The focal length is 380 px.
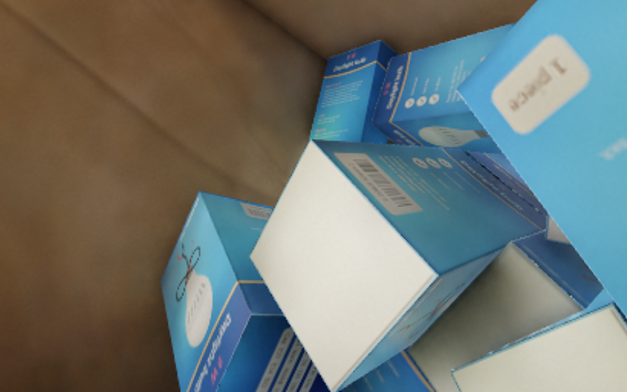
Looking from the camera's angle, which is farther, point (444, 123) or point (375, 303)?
point (444, 123)

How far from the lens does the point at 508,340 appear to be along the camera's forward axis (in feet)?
0.401

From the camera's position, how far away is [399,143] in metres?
0.315

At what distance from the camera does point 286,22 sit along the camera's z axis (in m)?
0.324

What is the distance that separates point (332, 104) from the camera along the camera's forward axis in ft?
1.087

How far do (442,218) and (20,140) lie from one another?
230 millimetres

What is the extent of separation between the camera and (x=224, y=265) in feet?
0.644

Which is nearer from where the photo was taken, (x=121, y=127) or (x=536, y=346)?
(x=536, y=346)

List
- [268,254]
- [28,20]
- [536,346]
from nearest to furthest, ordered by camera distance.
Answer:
[536,346] → [268,254] → [28,20]

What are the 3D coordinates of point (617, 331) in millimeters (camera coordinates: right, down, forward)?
(79, 35, 91)

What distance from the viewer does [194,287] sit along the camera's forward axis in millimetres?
219

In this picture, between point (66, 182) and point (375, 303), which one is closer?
point (375, 303)

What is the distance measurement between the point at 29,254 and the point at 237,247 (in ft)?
0.376

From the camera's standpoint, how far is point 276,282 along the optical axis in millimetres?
160

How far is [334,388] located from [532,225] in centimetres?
10.5

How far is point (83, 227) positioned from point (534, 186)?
254mm

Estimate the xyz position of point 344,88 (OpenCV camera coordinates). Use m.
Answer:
(0.030, -0.095, 0.325)

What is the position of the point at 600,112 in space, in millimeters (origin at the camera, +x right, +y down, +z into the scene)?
(52, -15, 61)

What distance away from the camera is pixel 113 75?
26.2 cm

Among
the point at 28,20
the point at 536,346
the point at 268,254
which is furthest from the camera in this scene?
the point at 28,20

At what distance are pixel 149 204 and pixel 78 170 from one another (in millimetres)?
46

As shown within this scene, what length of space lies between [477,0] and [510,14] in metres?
0.026

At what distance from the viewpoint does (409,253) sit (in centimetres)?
10.7
